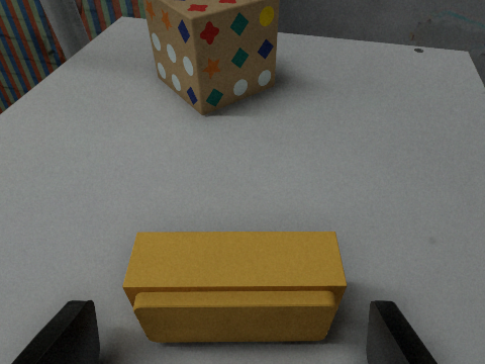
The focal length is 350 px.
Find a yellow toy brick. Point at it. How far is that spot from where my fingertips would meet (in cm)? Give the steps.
Where the fingertips would meet: at (233, 301), depth ≈ 12.4 cm
Yellow toy brick: at (166, 277), depth ≈ 10.2 cm
Forward = object depth − fingertip depth = 10.2 − 12.4 = -2.2 cm
Right of the fingertips ≈ -1.8 cm
Down from the fingertips ≈ -1.4 cm
Total distance = √(forward² + right² + down²) = √((-2.2)² + (-1.8)² + (-1.4)²) = 3.2 cm
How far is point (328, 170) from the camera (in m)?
0.18
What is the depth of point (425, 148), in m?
0.20
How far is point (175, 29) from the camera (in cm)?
19.0
